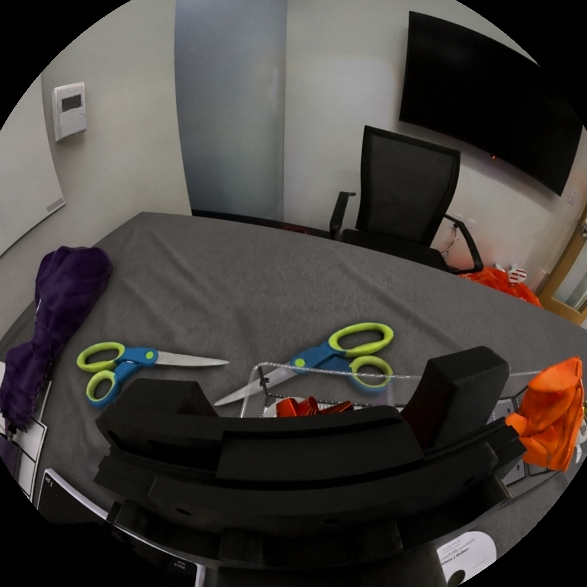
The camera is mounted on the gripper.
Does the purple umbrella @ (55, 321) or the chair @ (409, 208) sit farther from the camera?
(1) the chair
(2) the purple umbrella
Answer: (1) the chair
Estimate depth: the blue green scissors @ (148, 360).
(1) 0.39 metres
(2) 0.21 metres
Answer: (2) 0.21 metres
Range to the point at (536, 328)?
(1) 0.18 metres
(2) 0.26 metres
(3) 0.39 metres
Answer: (2) 0.26 metres
